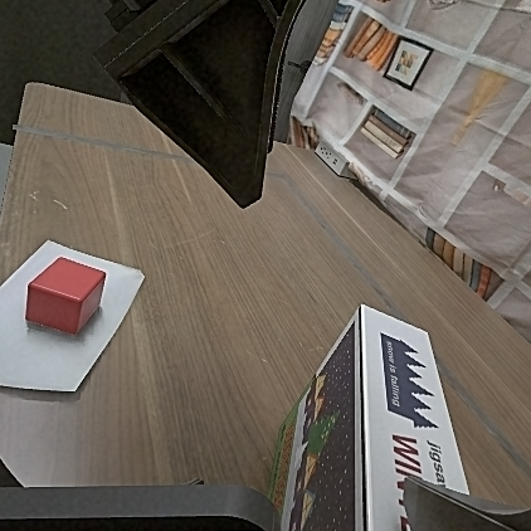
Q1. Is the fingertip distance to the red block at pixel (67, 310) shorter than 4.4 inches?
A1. Nope

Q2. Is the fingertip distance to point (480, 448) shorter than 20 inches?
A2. Yep

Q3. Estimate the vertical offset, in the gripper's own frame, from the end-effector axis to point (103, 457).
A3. Down 3.4 inches

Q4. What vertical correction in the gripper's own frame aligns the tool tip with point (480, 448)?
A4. Down 7.9 inches

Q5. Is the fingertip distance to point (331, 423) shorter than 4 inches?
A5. Yep

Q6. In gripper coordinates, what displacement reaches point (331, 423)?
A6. Right 0.6 inches, down 1.3 inches and forward 2.7 inches

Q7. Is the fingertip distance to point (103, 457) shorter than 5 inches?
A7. Nope

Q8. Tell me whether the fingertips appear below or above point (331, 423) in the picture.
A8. Below

